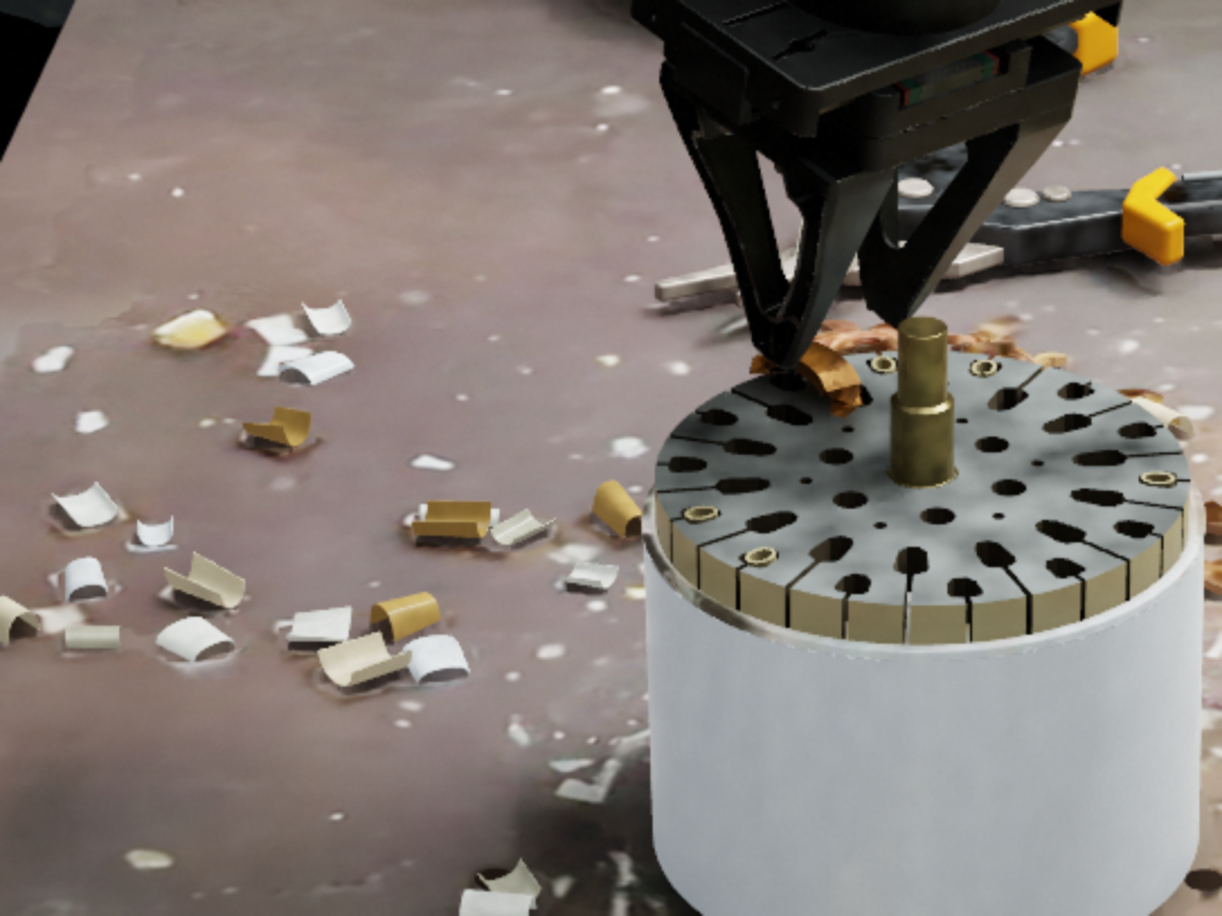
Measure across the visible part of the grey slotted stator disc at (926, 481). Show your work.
True size ~ 12.5 cm
Edge pixels: (655, 481), (1190, 481)
Size in pixels = 1190 - 655 = 535 px
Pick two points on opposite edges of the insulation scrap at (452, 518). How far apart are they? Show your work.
True size ~ 1.8 cm
Edge pixels: (425, 517), (490, 520)
Size in pixels = sqrt((490 - 425)**2 + (520 - 517)**2) = 65 px
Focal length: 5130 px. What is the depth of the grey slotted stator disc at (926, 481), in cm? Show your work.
Depth = focal length * true size / size in pixels = 5130 * 12.5 / 535 = 119.9 cm
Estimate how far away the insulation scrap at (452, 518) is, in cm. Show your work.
Depth = focal length * true size / size in pixels = 5130 * 1.8 / 65 = 142.1 cm
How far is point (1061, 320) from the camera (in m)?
1.50
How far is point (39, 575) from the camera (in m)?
1.37
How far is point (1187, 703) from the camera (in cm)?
119.4
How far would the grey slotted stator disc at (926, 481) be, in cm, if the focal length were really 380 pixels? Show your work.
Depth = focal length * true size / size in pixels = 380 * 12.5 / 535 = 8.9 cm
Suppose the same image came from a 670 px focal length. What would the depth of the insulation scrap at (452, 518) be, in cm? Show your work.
Depth = focal length * true size / size in pixels = 670 * 1.8 / 65 = 18.6 cm
